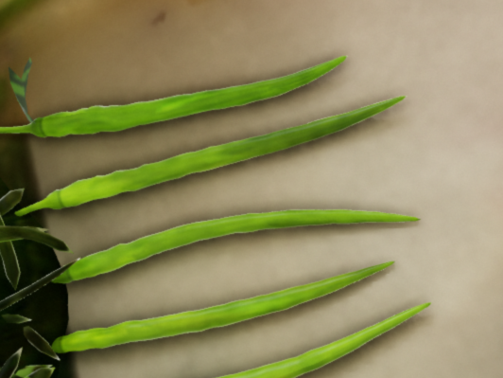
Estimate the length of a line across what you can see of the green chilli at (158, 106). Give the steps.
Actual size ≈ 23.7 cm
Edges: (27, 132), (322, 75)
Size in pixels = √((322 - 27)² + (132 - 75)²) = 300 px
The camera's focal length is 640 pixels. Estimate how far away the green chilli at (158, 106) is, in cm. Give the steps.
Distance = focal length · actual size / size in pixels = 640 · 23.7 / 300 = 50.6 cm
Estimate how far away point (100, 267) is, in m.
0.482
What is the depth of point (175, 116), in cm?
48.6
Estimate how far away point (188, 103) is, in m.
0.481
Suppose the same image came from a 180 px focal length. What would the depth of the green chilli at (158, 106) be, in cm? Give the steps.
Distance = focal length · actual size / size in pixels = 180 · 23.7 / 300 = 14.2 cm
